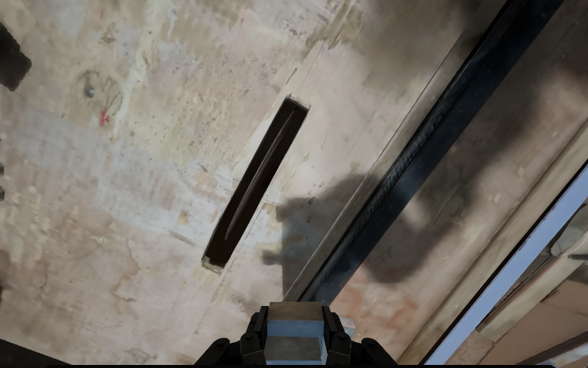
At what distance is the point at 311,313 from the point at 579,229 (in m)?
0.473

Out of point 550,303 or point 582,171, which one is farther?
point 550,303

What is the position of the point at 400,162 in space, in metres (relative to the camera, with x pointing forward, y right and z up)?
(0.265, 0.161, 0.032)

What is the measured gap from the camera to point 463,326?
332mm

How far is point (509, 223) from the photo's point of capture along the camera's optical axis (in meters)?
0.290

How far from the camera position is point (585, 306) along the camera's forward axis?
334 mm

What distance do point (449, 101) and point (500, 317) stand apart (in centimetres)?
41.3

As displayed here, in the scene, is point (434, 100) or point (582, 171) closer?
point (434, 100)

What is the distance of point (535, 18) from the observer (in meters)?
0.201

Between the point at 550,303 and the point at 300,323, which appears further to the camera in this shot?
the point at 550,303

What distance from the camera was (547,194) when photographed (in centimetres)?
27.8

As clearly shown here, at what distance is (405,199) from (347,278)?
15.2 centimetres

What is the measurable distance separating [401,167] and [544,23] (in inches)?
8.42

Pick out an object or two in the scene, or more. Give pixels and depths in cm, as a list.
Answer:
- long dark bar (496, 64): 21.2 cm
- long pale blue strip (520, 263): 30.2 cm
- block (286, 326): 15.5 cm
- light wood strip (533, 284): 31.2 cm

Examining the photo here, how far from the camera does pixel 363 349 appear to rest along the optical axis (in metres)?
0.117

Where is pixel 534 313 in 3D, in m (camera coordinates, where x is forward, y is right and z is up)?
(0.337, 0.463, -0.250)

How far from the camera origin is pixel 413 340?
35.5 cm

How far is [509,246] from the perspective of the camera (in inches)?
11.80
